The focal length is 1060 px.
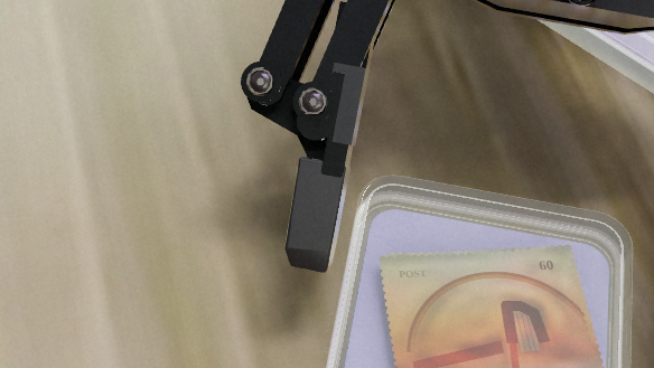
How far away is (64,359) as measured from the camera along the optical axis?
0.213m

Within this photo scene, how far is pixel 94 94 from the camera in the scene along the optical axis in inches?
9.96

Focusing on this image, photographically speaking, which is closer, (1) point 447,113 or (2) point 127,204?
(2) point 127,204

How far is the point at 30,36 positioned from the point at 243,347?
10.1cm

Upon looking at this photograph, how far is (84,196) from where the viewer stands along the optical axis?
23.6cm

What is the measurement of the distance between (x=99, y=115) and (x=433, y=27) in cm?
8.8

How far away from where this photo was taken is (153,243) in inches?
9.06

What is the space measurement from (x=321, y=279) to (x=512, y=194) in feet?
0.165

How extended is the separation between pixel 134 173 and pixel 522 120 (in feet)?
0.307

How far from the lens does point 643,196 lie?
247 mm

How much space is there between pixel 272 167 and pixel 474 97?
0.177 feet

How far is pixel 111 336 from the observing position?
0.217 m

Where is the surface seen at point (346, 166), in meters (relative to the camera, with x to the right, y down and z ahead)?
(0.003, -0.003, 0.190)

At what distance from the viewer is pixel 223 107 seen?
253 millimetres

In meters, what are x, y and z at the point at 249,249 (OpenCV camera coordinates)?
(-0.017, 0.014, 0.231)

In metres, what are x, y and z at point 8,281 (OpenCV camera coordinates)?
(-0.068, 0.021, 0.222)

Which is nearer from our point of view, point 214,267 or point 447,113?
point 214,267

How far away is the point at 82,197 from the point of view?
0.236 meters

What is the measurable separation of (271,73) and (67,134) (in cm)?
8.0

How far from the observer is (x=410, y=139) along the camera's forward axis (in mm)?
252
